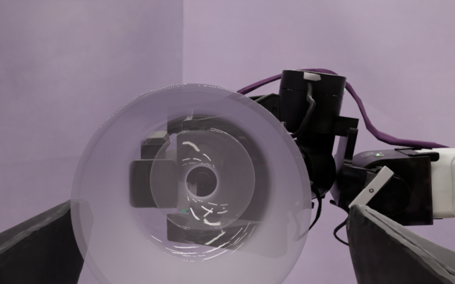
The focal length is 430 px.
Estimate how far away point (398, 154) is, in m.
0.376
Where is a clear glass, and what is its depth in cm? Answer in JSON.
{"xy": [197, 208], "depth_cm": 19.7}
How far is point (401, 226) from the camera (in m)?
0.119
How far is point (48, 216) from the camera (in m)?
0.124
